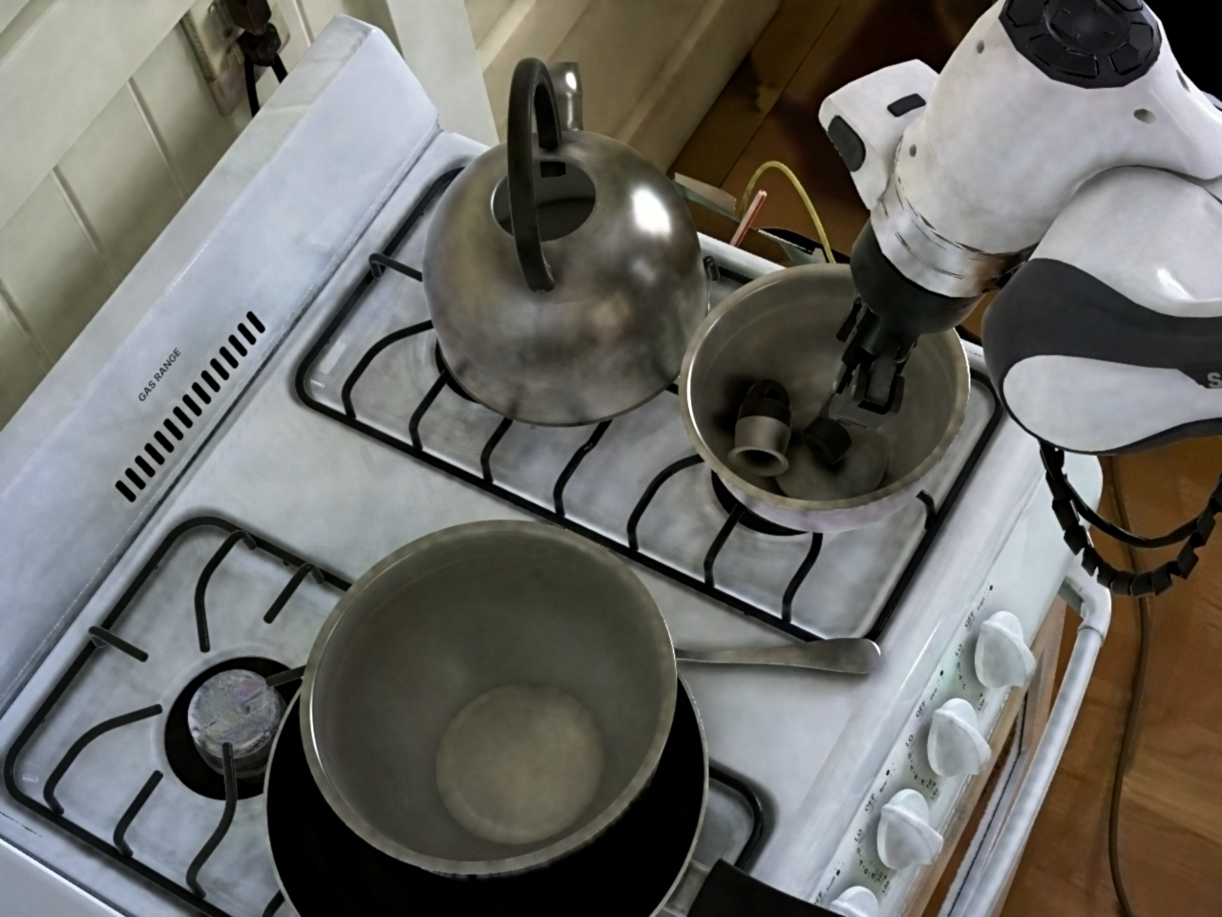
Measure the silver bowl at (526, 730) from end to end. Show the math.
Physical span ≈ 21.5 cm
Opposite edges: (422, 868), (554, 526)
Span in the image = √((554 - 422)² + (868 - 526)²) = 367 px
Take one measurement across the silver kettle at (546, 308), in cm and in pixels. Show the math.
Physical span ≈ 19.7 cm
Opposite edges: (490, 409), (636, 151)
Span in the image = √((636 - 490)² + (409 - 151)²) = 296 px
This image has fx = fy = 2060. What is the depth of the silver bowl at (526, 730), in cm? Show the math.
Distance from the camera = focal length · physical span / span in the image = 2060 · 21.5 / 367 = 120.7 cm
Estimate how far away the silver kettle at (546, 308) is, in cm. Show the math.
Distance from the camera = focal length · physical span / span in the image = 2060 · 19.7 / 296 = 137.1 cm
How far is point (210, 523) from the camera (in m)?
1.41
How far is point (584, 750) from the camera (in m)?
1.26
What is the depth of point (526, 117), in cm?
121.8
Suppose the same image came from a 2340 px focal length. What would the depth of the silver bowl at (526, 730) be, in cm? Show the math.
Distance from the camera = focal length · physical span / span in the image = 2340 · 21.5 / 367 = 137.1 cm
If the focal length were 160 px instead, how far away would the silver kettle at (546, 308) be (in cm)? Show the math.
Distance from the camera = focal length · physical span / span in the image = 160 · 19.7 / 296 = 10.6 cm
